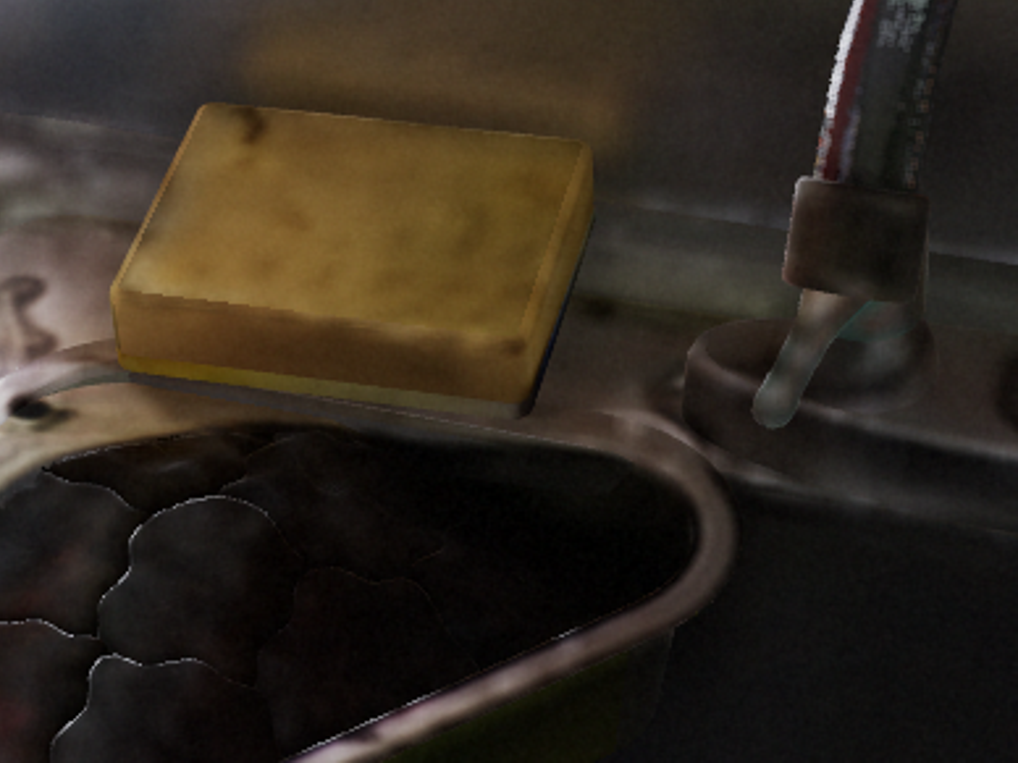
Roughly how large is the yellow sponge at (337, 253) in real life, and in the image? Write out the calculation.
Real size ≈ 10.2 cm
Opposite edges: (139, 228), (574, 283)
Size in the image = √((574 − 139)² + (283 − 228)²) = 438 px
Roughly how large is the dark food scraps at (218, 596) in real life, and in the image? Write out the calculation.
Real size ≈ 3.8 cm
Opposite edges: (131, 555), (283, 628)
Size in the image = √((283 − 131)² + (628 − 555)²) = 169 px
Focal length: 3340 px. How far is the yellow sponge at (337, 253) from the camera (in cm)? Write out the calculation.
Depth = focal length × real size ÷ size in the image = 3340 × 10.2 ÷ 438 = 77.8 cm
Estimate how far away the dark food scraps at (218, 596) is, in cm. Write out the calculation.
Depth = focal length × real size ÷ size in the image = 3340 × 3.8 ÷ 169 = 75.1 cm
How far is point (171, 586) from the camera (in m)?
0.72
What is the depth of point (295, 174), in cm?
79.3
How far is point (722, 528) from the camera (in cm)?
71.6
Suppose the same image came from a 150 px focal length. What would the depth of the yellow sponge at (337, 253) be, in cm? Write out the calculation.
Depth = focal length × real size ÷ size in the image = 150 × 10.2 ÷ 438 = 3.5 cm
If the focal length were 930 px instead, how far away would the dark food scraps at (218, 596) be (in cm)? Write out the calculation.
Depth = focal length × real size ÷ size in the image = 930 × 3.8 ÷ 169 = 20.9 cm
